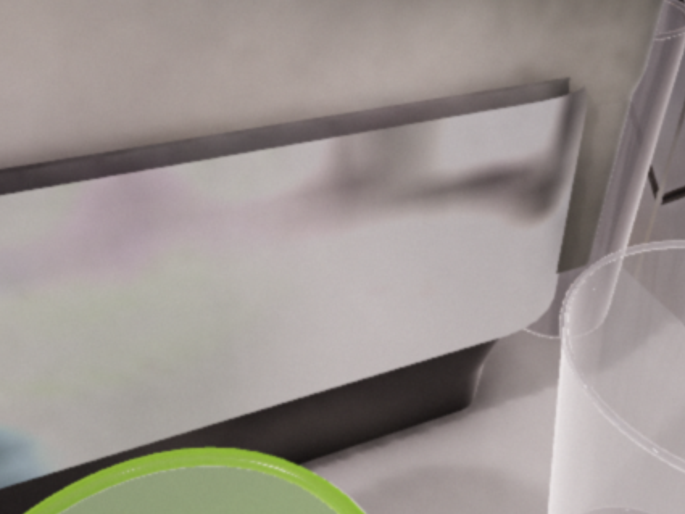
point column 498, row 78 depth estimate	16 cm.
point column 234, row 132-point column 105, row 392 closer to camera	Point column 234, row 132.
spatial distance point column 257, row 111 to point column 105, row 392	7 cm.
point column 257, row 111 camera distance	14 cm.
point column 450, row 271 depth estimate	18 cm.
